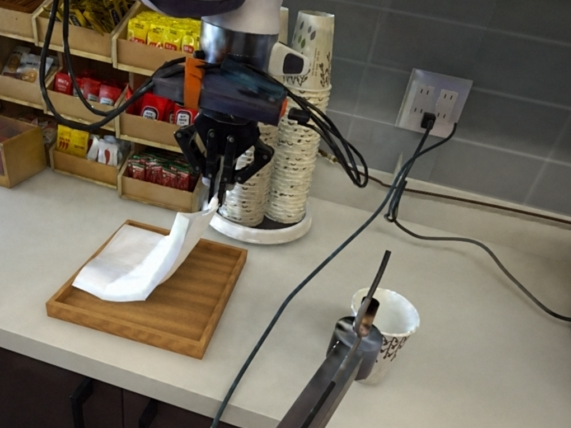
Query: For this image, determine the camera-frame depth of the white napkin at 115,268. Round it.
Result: 69 cm
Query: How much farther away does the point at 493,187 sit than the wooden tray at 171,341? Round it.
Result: 38 cm
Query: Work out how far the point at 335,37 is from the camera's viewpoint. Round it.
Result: 90 cm
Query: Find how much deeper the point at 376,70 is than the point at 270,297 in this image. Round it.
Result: 18 cm
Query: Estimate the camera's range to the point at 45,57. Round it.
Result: 45 cm
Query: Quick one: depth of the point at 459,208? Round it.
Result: 100 cm
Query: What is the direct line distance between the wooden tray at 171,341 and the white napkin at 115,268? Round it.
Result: 17 cm
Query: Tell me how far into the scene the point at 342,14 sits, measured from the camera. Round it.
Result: 88 cm
